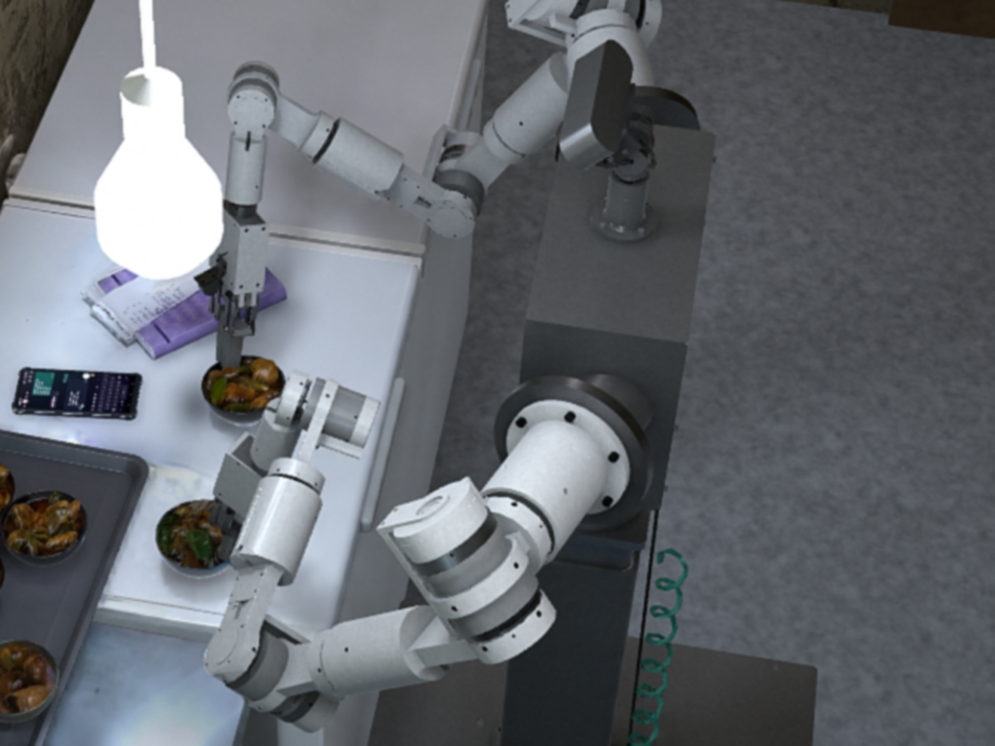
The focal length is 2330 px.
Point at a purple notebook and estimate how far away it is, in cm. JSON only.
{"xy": [169, 339], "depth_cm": 312.5}
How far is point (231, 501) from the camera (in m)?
2.709
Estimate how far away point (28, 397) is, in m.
3.062
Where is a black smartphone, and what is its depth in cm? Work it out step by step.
Position in the image: (43, 391)
Edges: (16, 390), (138, 397)
Size in pixels = √((138 − 16)² + (397 − 390)²) = 122 px
Real size ≈ 16.1 cm
Distance from the camera = focal length × real size ÷ size in pixels = 2330 × 16.1 ÷ 122 = 307.5 cm
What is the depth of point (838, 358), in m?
4.341
